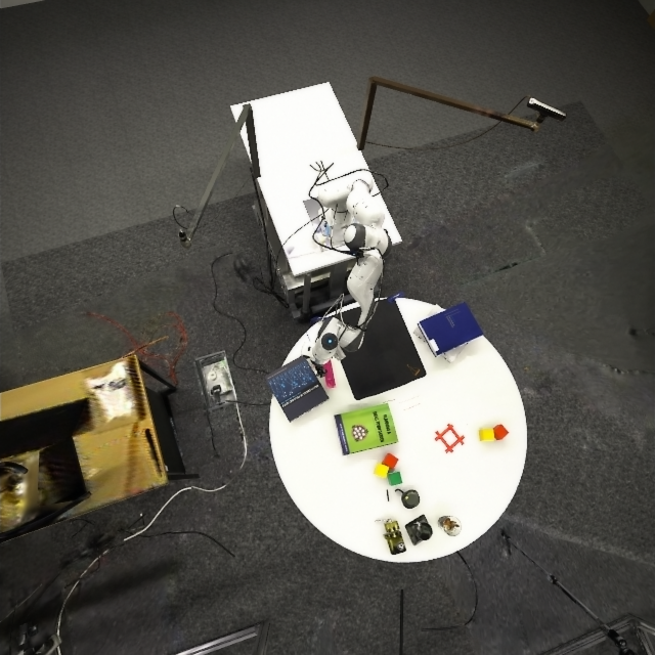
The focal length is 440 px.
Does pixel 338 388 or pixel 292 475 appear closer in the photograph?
pixel 292 475

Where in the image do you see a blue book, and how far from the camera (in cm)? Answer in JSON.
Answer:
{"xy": [446, 324], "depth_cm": 211.5}

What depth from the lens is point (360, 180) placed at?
1.895m

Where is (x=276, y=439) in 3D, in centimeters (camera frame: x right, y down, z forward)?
(-22.7, 50.1, 197.8)

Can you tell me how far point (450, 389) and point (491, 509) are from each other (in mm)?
545

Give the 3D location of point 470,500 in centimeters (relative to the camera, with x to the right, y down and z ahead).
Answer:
(62.9, 76.4, 194.9)

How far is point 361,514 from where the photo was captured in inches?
74.99

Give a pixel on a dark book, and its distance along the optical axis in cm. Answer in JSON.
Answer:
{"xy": [293, 391], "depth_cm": 200.1}

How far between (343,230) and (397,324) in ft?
1.760

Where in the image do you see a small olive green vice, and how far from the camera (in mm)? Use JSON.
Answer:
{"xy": [394, 532], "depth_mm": 1850}

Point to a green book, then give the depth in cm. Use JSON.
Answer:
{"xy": [375, 419], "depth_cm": 198.3}

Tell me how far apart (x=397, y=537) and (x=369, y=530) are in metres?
0.121

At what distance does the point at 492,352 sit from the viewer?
2169mm

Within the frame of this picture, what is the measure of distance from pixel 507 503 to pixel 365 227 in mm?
1352

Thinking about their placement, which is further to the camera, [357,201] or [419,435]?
[419,435]

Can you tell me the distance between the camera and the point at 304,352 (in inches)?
73.79

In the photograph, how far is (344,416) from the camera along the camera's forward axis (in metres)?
1.984

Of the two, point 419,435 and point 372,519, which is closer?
point 372,519

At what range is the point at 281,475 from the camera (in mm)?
1933

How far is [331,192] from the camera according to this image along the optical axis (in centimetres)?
189.3

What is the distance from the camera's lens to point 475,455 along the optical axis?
2011 millimetres
